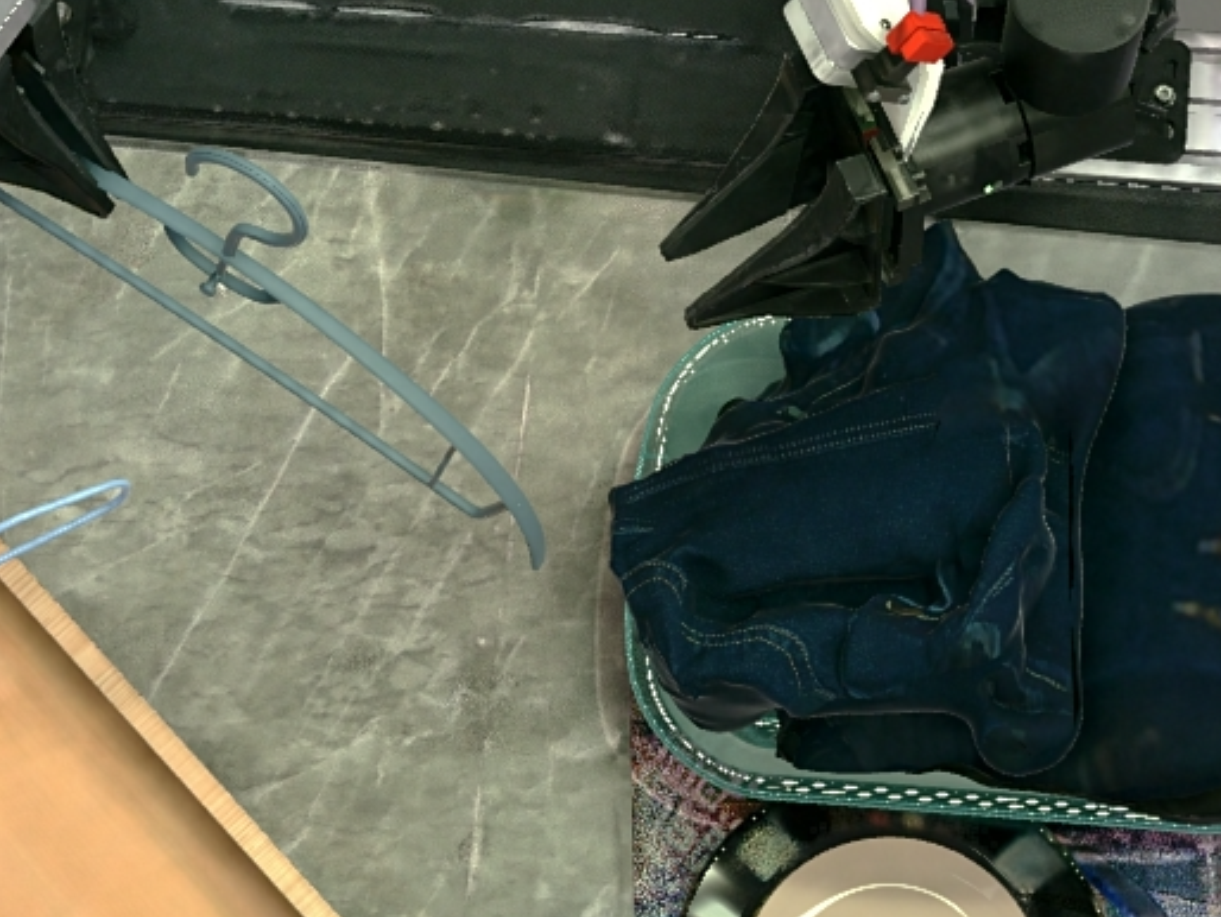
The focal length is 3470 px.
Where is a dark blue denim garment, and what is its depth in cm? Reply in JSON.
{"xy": [958, 564], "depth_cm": 170.6}
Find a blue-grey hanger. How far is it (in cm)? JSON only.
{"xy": [471, 443], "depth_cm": 156.1}
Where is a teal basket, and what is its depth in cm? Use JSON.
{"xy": [723, 763], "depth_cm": 173.9}
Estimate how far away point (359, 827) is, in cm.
182.9
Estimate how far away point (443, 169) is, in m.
1.915
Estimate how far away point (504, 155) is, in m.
1.930
